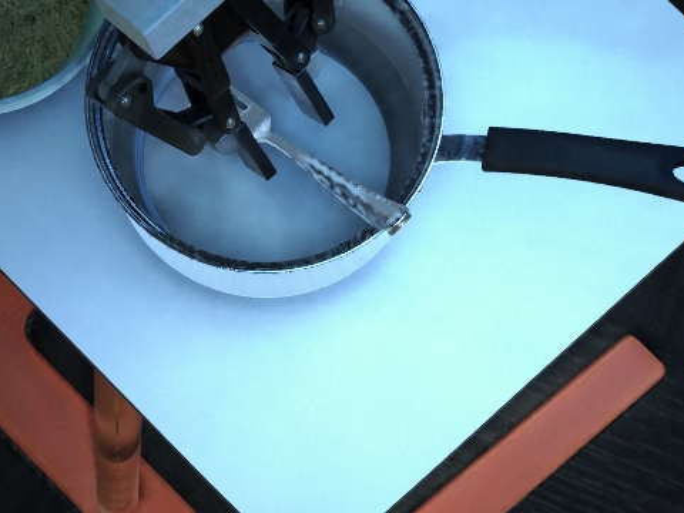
3D distance between the light blue bowl at pixel [83, 50] and the fork at pixel [361, 203] - 0.16 m
range to the light blue bowl at pixel [83, 50] - 1.23 m
the fork at pixel [361, 203] distance from lens - 1.20 m
3D distance between the spot at pixel [388, 275] and the spot at pixel [346, 458] - 0.10 m
